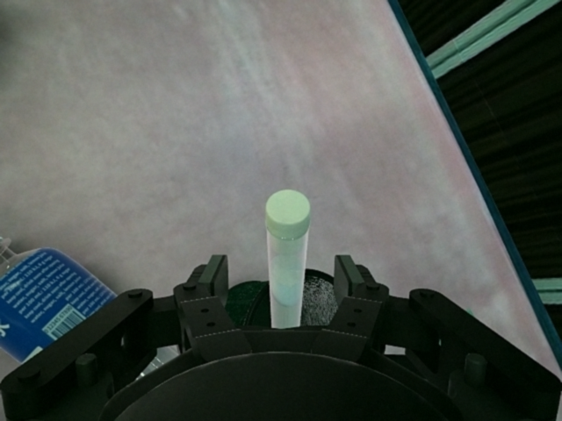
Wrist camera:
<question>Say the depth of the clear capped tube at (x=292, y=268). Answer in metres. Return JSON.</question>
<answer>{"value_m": 0.204}</answer>
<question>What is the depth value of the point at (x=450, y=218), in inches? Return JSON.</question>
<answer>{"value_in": 18.2}</answer>
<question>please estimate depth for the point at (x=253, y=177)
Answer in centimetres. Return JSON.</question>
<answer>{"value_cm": 37.4}</answer>
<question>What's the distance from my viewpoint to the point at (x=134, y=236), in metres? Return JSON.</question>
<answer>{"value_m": 0.319}</answer>
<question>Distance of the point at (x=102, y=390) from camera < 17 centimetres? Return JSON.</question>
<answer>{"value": true}</answer>
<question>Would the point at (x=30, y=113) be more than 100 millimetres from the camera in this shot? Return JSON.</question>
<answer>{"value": true}</answer>
